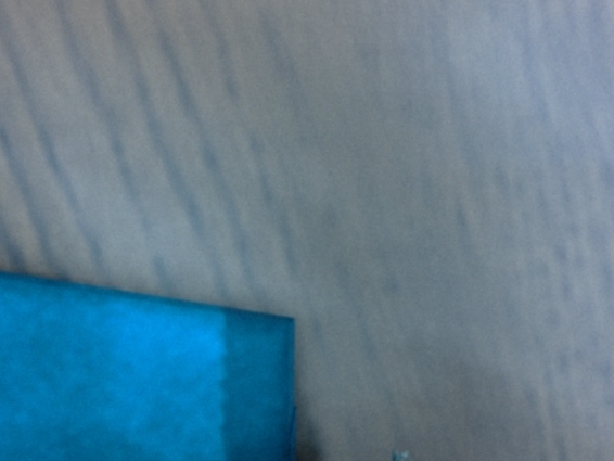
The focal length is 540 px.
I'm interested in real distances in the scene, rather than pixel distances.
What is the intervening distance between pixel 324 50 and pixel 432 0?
23 mm

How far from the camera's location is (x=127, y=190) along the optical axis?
4.37 inches

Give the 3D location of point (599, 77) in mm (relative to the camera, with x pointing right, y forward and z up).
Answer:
(58, 117, 30)

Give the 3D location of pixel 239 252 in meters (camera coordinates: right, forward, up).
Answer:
(-0.014, 0.112, -0.005)

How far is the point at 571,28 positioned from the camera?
0.385ft

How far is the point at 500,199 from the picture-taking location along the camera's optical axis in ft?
0.379

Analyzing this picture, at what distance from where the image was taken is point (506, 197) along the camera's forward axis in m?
0.116

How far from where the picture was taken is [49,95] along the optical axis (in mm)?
111

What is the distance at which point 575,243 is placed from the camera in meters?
0.116

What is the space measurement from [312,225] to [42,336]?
5.9cm

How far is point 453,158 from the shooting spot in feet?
0.378

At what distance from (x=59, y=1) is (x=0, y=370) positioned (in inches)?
2.92

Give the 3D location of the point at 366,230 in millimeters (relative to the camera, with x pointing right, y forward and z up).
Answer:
(12, 114, -1)

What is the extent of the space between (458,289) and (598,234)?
0.101ft

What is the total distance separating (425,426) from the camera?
113mm

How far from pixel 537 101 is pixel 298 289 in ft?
0.201

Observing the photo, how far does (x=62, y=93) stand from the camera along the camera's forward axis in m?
0.111

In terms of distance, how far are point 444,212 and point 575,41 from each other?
0.138 ft
